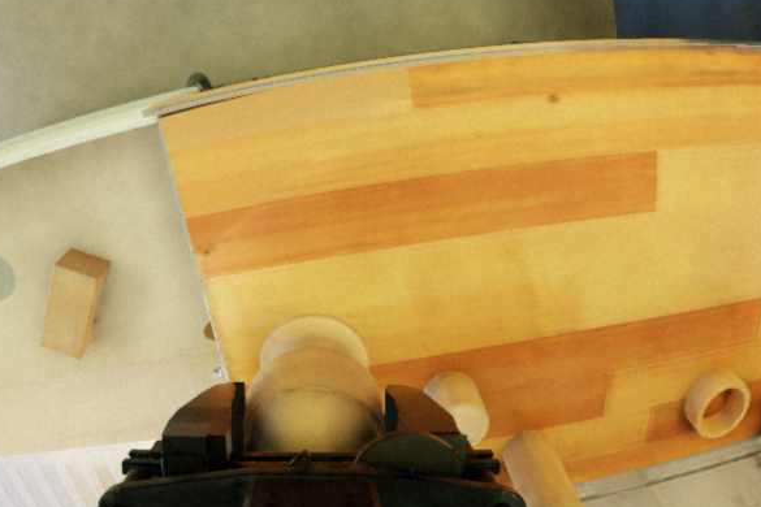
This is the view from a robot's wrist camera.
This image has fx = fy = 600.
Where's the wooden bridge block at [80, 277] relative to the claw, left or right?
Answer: left
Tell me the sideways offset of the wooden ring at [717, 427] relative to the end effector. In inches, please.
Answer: right 9.7 inches
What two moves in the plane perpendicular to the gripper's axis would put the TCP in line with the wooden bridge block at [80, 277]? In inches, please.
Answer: left 5.5 inches, up 1.2 inches
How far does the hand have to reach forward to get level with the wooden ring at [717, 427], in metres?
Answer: 0.100 metres
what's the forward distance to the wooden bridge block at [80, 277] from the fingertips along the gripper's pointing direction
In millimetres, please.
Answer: 150 millimetres
